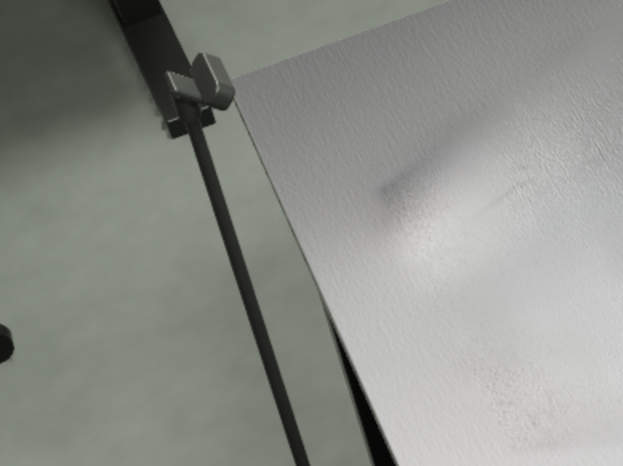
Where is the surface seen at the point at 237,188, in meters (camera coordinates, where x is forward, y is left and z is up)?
(6.052, 0.108, 0.065)

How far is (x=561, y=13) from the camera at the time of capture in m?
4.990

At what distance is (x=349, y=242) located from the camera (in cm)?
475.5

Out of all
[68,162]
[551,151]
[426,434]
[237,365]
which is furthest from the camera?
[68,162]

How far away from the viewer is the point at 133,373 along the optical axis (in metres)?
5.791

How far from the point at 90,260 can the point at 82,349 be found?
7.67 inches

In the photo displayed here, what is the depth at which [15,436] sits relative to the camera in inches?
226.30

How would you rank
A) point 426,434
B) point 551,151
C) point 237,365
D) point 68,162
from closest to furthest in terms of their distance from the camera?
point 426,434 → point 551,151 → point 237,365 → point 68,162

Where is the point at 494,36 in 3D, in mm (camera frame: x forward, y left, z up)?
(4987, -219, 237)

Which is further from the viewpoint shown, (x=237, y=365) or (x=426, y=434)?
(x=237, y=365)

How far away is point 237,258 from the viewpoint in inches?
176.81

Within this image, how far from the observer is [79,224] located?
239.10 inches

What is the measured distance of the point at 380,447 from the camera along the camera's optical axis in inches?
210.25

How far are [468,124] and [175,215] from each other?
123.3 centimetres

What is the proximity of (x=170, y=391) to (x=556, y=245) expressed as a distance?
1.193 metres

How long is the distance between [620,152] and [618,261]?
0.190 meters

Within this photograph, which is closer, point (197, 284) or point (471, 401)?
point (471, 401)

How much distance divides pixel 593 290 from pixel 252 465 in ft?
3.605

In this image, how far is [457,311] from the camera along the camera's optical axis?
4.621 metres

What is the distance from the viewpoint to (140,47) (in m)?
6.311

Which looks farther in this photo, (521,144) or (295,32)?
(295,32)

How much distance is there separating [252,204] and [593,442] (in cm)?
167.3

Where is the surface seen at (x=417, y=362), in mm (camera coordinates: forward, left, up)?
(4572, -117, -143)
